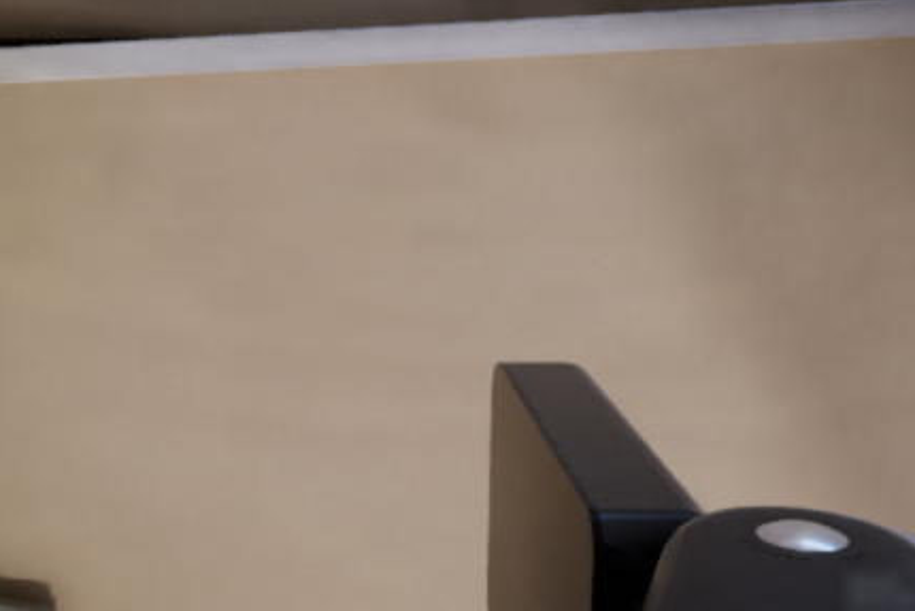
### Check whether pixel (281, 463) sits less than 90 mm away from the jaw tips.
No.

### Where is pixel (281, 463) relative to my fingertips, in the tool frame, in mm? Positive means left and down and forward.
(-12, 48, 165)

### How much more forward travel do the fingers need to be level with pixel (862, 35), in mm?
158

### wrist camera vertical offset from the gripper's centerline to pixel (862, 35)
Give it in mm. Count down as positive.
-35

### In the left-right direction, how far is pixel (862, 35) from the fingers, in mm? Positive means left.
-118

